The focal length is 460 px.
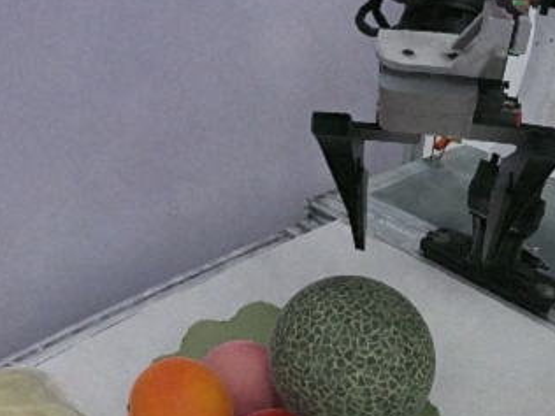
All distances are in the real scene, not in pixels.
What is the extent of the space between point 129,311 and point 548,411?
1.551 feet

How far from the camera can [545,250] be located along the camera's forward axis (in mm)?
602

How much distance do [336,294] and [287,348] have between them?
4.8 centimetres

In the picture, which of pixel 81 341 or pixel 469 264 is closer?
pixel 81 341

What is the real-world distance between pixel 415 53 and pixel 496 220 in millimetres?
150

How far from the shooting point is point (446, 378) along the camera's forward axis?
1.324 feet

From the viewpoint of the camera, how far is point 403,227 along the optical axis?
26.40 inches

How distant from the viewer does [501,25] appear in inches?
6.01

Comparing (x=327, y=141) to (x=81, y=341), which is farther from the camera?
(x=81, y=341)

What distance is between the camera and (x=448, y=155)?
37.18 inches

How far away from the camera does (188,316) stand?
0.50m

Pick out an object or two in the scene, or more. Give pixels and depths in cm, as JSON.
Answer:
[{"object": "dark green round fruit", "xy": [341, 351], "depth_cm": 26.6}]

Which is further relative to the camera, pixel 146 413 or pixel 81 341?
pixel 81 341

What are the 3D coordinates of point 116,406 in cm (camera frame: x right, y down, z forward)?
(-15.8, 17.7, 39.0)

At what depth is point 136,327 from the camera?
488 millimetres

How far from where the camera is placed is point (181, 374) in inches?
10.65

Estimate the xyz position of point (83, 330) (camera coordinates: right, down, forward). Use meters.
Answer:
(-0.232, 0.134, 0.499)

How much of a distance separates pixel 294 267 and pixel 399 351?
31.8 centimetres
